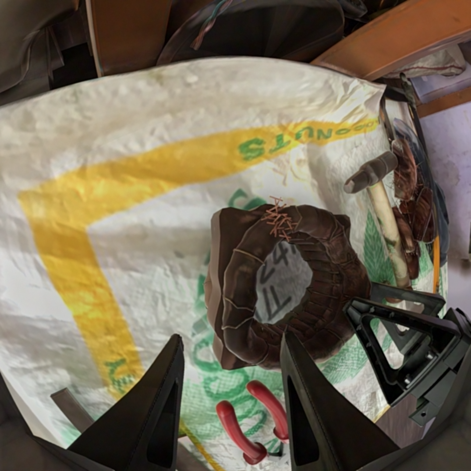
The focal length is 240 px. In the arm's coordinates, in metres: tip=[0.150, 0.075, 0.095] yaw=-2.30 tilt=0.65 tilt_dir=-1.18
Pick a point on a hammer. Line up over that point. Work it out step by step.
Hammer: pixel (381, 204)
Going straight down, the gripper lands at: (198, 298)
Offset right in the picture: about 0.208 m
Offset up in the picture: about 0.089 m
Picture right, in the arm's axes = (cos(yaw), sin(yaw)) = (cos(-2.30), sin(-2.30)) = (-0.666, -0.746)
Picture up, in the arm's axes = (-sin(yaw), cos(yaw)) = (0.746, -0.666)
Move = offset right * picture right + offset up * picture up = 0.208 * (-0.666, -0.746) + 0.089 * (0.746, -0.666) = (-0.072, -0.214) m
Target = tip + move = (0.150, 0.075) + (-0.072, -0.214) = (0.078, -0.139) m
Distance to move = sqrt((-0.072)^2 + (-0.214)^2) = 0.226 m
Lined up to begin with (within 0.02 m)? 0.226 >= 0.02, so no
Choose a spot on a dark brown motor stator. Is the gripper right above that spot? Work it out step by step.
Dark brown motor stator: pixel (229, 256)
Going straight down, the gripper lands at: (198, 298)
Offset right in the picture: about 0.011 m
Offset up in the picture: about 0.037 m
Picture right, in the arm's axes = (cos(yaw), sin(yaw)) = (cos(-2.30), sin(-2.30)) = (-0.666, -0.746)
Picture up, in the arm's axes = (-sin(yaw), cos(yaw)) = (0.746, -0.666)
Move = offset right * picture right + offset up * picture up = 0.011 * (-0.666, -0.746) + 0.037 * (0.746, -0.666) = (0.020, -0.033) m
Target = tip + move = (0.150, 0.075) + (0.020, -0.033) = (0.170, 0.042) m
Distance to move = sqrt(0.020^2 + (-0.033)^2) = 0.039 m
Lined up (within 0.02 m)? 0.039 >= 0.02, so no
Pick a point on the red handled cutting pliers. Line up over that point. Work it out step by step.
Red handled cutting pliers: pixel (264, 395)
Going straight down, the gripper lands at: (198, 298)
Offset right in the picture: about 0.047 m
Offset up in the picture: about -0.086 m
Picture right, in the arm's axes = (cos(yaw), sin(yaw)) = (cos(-2.30), sin(-2.30)) = (-0.666, -0.746)
Picture up, in the arm's axes = (-sin(yaw), cos(yaw)) = (0.746, -0.666)
Move = offset right * picture right + offset up * picture up = 0.047 * (-0.666, -0.746) + (-0.086) * (0.746, -0.666) = (-0.095, 0.022) m
Target = tip + move = (0.150, 0.075) + (-0.095, 0.022) = (0.055, 0.097) m
Distance to move = sqrt((-0.095)^2 + 0.022^2) = 0.098 m
Lined up to begin with (within 0.02 m)? 0.098 >= 0.02, so no
